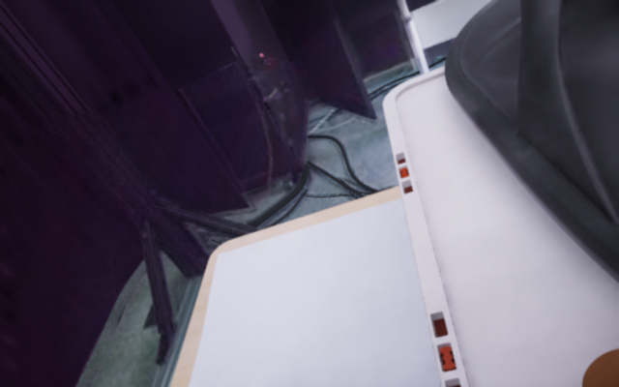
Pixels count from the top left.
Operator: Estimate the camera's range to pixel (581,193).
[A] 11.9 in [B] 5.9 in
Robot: B
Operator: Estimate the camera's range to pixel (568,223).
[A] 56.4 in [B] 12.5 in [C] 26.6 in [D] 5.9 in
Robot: D
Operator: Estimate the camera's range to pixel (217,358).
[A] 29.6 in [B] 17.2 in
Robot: B
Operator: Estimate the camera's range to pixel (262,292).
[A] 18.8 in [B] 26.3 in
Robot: A
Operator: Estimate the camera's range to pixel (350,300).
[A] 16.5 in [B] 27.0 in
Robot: A
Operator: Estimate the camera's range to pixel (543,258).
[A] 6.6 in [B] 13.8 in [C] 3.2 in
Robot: A
